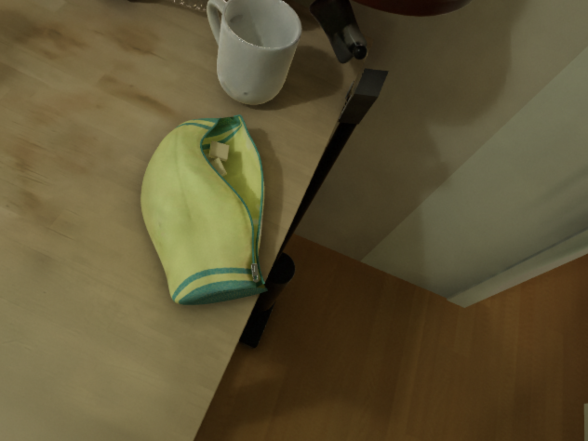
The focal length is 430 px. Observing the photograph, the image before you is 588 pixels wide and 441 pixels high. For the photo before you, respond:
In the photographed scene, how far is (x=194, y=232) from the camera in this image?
1.218 feet

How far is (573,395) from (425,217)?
0.888 metres

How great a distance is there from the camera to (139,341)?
36.7cm

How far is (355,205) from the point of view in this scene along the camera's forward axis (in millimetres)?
1247

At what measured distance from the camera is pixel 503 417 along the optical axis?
4.586 ft

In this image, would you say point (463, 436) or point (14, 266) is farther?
point (463, 436)

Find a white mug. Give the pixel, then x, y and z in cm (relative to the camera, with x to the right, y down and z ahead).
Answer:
(271, 27), at (-2.6, -21.6, 48.2)

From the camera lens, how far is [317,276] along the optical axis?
4.769ft

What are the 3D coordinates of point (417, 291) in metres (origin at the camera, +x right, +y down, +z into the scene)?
(0.428, 0.248, 1.522)

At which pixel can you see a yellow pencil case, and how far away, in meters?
[200,265], 0.365 meters

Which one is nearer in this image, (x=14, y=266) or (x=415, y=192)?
(x=14, y=266)

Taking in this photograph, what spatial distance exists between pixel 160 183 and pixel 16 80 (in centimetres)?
21.7

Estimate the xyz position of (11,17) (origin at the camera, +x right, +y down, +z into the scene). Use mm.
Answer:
(-322, -232, 480)

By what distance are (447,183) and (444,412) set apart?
0.753 metres

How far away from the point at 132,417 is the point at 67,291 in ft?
0.396

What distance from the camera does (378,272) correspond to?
1518 millimetres

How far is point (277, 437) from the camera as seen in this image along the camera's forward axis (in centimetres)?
120.7

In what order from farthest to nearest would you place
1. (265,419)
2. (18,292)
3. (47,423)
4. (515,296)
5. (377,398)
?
(515,296)
(377,398)
(265,419)
(18,292)
(47,423)

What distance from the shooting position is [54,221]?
1.288 ft
